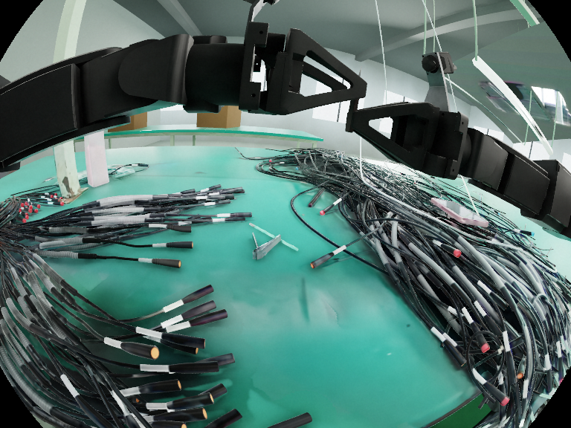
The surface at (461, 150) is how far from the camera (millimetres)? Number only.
153
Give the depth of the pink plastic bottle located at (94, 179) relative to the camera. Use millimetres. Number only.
414
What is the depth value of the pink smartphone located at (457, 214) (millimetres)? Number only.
328
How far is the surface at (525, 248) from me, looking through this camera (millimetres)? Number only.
245
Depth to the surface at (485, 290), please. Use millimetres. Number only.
163
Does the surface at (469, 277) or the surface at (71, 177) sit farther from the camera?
surface at (71, 177)
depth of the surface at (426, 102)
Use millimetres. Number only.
157
